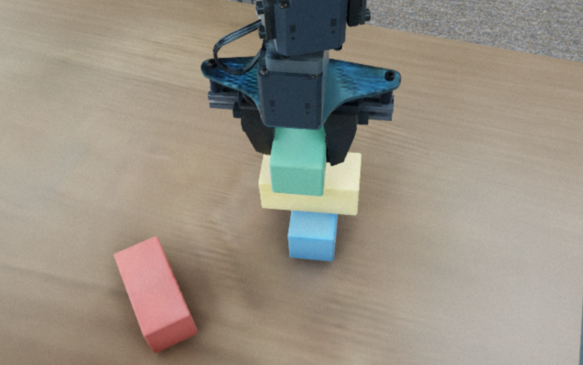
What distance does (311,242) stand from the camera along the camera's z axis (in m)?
0.39

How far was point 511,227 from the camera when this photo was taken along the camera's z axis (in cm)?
41.9

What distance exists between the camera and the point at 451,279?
0.40 meters

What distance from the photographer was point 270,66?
265mm

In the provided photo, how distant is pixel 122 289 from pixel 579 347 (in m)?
0.29

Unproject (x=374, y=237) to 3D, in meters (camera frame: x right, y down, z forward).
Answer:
(0.057, 0.037, 0.419)

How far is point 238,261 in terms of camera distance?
41.2 centimetres

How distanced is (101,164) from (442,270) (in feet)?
0.86

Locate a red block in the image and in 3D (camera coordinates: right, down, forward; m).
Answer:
[162, 327], at (-0.075, 0.084, 0.356)

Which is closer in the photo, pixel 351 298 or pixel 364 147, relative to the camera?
pixel 351 298

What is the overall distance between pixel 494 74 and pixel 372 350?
25.8cm

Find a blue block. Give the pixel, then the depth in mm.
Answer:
(318, 234), 388 mm

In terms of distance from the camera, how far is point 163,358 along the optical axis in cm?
37.5

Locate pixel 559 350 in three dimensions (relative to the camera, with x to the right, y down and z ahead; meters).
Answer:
(0.160, 0.100, 0.369)

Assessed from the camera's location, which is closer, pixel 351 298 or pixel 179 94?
pixel 351 298

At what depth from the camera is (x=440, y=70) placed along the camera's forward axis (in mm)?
508

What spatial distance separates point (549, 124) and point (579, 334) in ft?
0.55

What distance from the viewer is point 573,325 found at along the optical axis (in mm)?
378

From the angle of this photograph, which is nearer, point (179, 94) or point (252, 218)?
point (252, 218)
